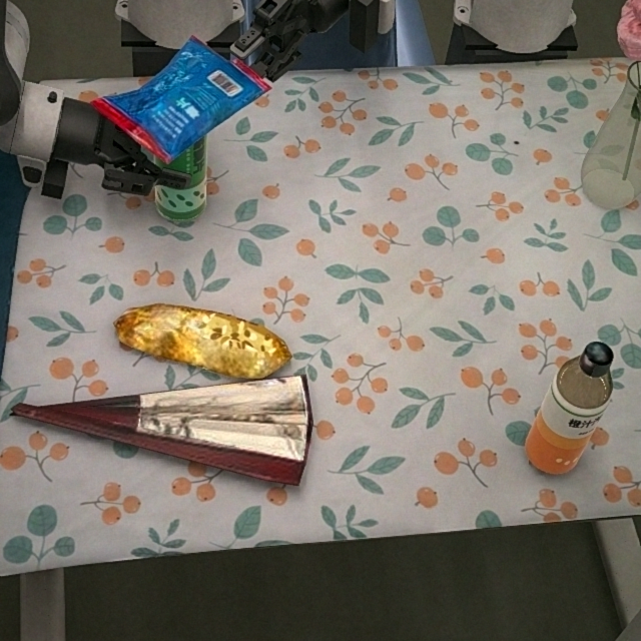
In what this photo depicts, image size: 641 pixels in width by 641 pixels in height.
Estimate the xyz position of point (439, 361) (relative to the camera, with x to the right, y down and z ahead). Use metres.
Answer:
(0.143, 0.049, 1.477)

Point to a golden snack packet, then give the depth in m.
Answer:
(180, 326), 1.439 m

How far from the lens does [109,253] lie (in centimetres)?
152.4

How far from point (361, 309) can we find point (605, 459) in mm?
343

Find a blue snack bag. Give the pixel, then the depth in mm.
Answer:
[160,108], 1384 mm

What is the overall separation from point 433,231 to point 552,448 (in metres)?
0.371

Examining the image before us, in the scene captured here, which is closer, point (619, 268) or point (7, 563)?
point (7, 563)

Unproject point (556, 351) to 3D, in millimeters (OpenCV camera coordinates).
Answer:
(290, 38, 1501)

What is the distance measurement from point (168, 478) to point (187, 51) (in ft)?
1.645

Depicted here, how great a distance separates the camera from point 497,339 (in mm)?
1503

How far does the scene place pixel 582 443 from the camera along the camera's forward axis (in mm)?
1337

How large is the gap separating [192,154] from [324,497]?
43.9cm

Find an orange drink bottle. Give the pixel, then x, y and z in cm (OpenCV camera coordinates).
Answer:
(577, 418), at (27.0, 10.3, 128.6)

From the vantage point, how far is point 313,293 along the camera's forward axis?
1517 millimetres

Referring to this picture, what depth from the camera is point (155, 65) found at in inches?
69.30

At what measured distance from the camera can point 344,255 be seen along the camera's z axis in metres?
1.556

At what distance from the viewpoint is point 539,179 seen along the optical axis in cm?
166.2

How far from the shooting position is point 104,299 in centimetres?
148.3

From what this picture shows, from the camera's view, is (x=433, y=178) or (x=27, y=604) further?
(x=27, y=604)
